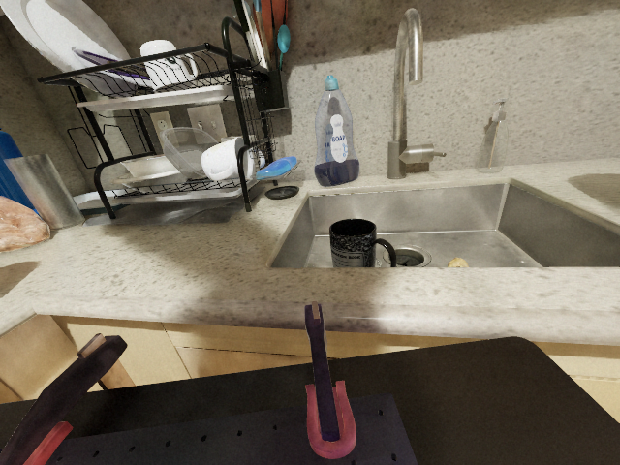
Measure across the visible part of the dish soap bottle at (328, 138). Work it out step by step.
Actual size: about 10.4 cm
Edge pixels: (315, 138), (352, 138)
Apparent size = 352 - 315 = 37 px
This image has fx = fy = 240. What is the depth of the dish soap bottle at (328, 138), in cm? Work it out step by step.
Depth = focal length * actual size / apparent size = 240 * 10.4 / 37 = 67.5 cm
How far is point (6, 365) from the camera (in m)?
0.348
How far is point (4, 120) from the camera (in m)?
0.754
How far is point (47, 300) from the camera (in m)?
0.353
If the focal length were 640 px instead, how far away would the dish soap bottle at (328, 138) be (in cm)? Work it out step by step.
Depth = focal length * actual size / apparent size = 640 * 10.4 / 37 = 179.9 cm
